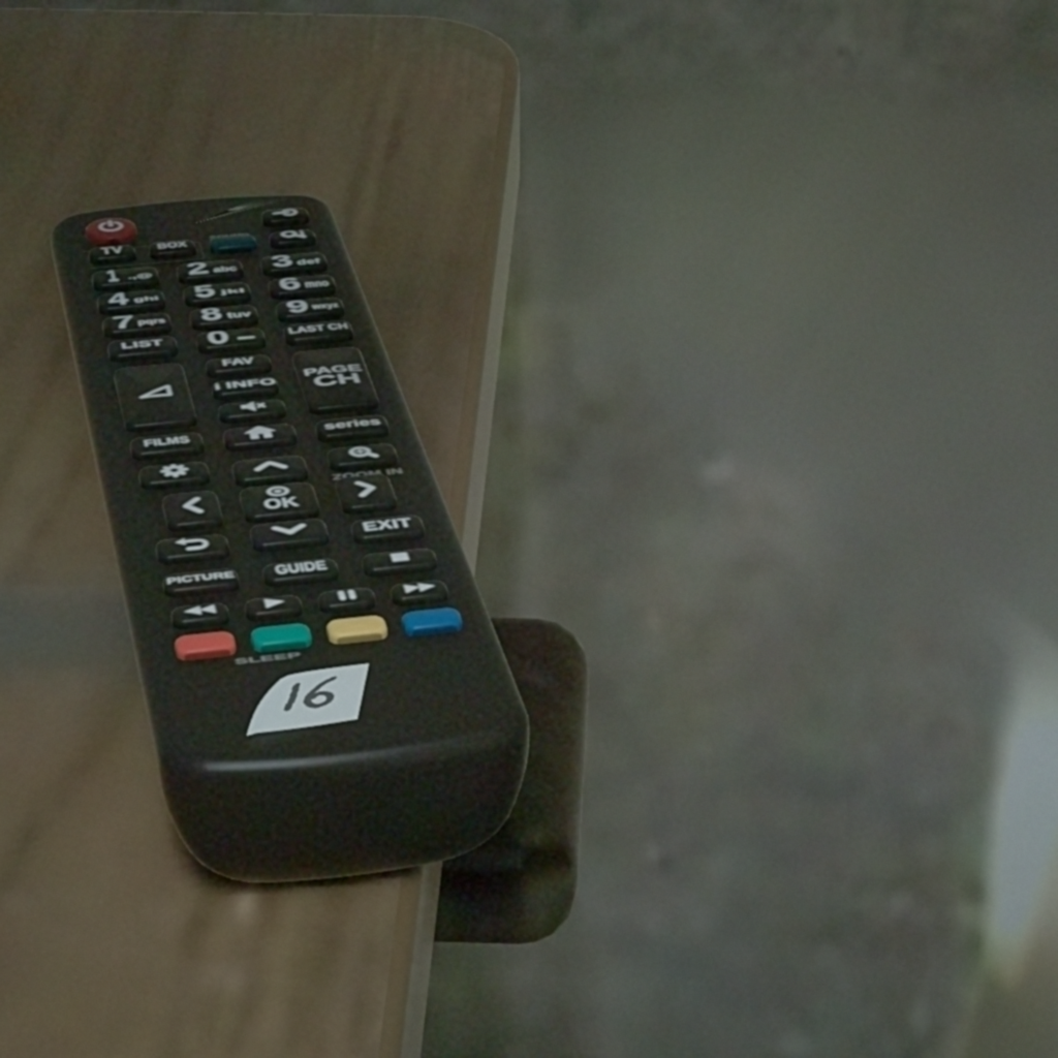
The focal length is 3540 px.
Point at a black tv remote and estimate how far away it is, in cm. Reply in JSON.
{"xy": [228, 337], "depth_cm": 51.3}
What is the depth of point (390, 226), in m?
0.590
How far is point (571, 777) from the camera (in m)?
0.508
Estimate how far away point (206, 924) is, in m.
0.425
